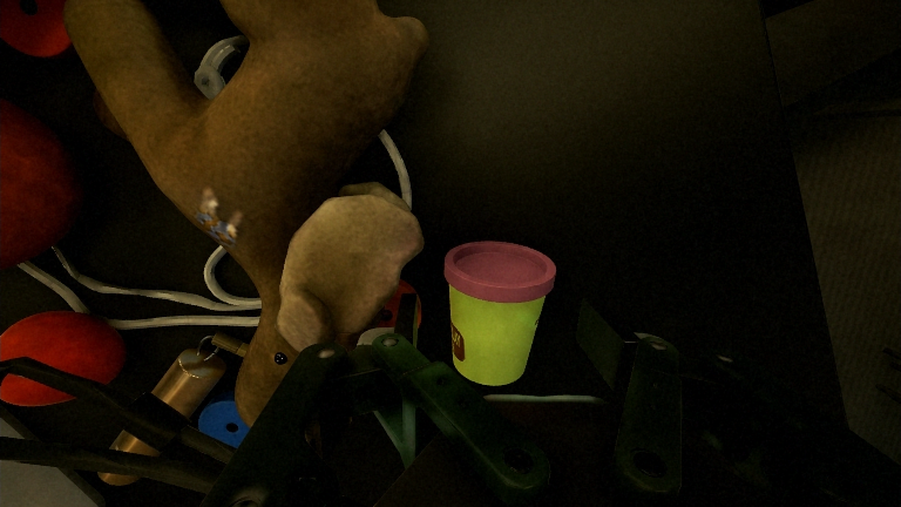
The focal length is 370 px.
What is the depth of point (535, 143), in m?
0.17
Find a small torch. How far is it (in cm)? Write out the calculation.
Position in the image: (195, 377)
Opposite edges: (176, 359), (212, 388)
Apparent size = √((212 − 176)² + (388 − 359)²) = 46 px
Physical size ≈ 2.3 cm
Depth = focal length × physical size / apparent size = 370 × 2.3 / 46 = 18.5 cm
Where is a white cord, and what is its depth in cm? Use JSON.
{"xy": [171, 296], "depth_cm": 18.4}
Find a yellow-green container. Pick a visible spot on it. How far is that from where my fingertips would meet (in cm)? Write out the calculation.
Where the fingertips would meet: at (497, 307), depth ≈ 17.2 cm
Yellow-green container: at (501, 350), depth ≈ 16.0 cm
Forward = object depth − fingertip depth = 16.0 − 17.2 = -1.2 cm
Right of the fingertips ≈ 0.0 cm
Down from the fingertips ≈ 1.7 cm
Straight-line distance = √(forward² + right² + down²) = √((-1.2)² + 0.0² + 1.7²) = 2.1 cm
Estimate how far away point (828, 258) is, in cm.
99.3
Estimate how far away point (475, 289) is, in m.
0.15
